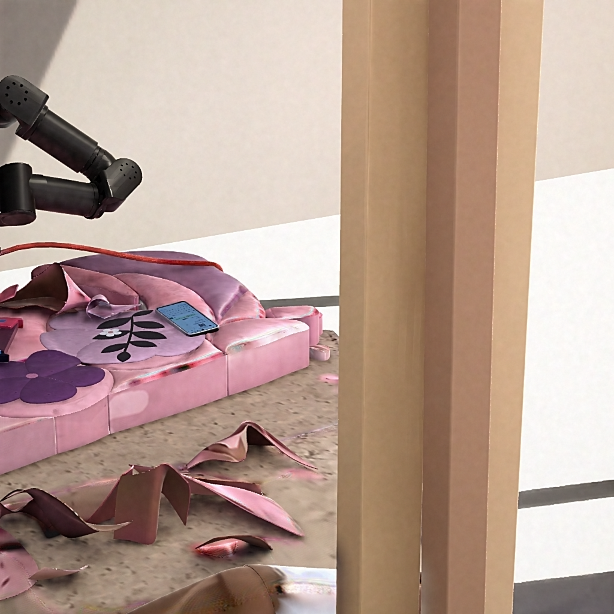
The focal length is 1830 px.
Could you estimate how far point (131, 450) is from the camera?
357.5cm

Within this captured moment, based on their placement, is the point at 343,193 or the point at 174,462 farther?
the point at 174,462

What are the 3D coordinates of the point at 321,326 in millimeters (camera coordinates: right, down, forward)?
(32, 44, 4132)

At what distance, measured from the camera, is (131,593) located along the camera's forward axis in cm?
305.5

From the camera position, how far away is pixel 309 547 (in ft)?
10.521

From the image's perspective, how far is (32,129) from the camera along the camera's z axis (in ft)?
13.392

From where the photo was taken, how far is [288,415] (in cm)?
373.2

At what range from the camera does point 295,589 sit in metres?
2.866

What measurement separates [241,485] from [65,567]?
393mm

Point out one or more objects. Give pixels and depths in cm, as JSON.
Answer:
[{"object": "smartphone", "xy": [187, 312], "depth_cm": 396.2}, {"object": "orange air hose", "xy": [170, 262], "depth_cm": 423.1}]

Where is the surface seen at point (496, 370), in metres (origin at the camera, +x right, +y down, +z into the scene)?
(0.262, 0.089, 2.542)

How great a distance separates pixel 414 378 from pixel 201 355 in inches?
50.66

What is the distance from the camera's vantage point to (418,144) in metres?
2.410

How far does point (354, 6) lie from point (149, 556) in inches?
47.82

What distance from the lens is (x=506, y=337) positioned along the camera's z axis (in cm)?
253.3

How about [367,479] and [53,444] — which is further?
[53,444]

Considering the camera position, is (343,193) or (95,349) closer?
(343,193)

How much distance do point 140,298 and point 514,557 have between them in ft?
5.530
